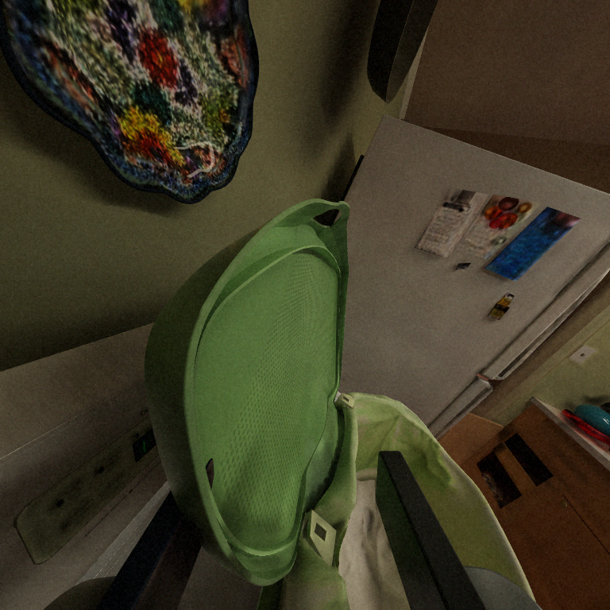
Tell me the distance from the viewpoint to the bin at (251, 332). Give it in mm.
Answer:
93 mm
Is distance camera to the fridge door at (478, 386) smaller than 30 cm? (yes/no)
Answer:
no
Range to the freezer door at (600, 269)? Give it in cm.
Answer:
52.6 cm
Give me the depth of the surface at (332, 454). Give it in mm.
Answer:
188 mm
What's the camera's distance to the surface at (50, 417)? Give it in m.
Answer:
0.116 m
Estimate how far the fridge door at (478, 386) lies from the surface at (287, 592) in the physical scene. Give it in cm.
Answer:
85.6 cm
